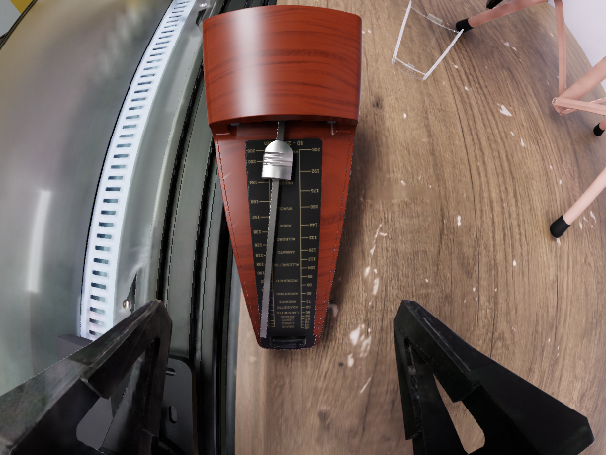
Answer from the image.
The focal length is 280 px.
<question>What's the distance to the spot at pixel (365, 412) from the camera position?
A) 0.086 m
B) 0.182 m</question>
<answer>B</answer>
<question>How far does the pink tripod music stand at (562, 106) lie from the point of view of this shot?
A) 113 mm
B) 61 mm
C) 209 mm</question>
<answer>C</answer>
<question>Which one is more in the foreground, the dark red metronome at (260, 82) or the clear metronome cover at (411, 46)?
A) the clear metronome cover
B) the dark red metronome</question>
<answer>B</answer>
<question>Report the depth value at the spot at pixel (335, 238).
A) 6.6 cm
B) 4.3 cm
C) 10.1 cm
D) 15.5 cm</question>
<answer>D</answer>
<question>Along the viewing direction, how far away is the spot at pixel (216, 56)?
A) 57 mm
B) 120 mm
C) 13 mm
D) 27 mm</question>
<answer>B</answer>
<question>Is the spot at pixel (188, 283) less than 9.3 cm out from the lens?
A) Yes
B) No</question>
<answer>B</answer>
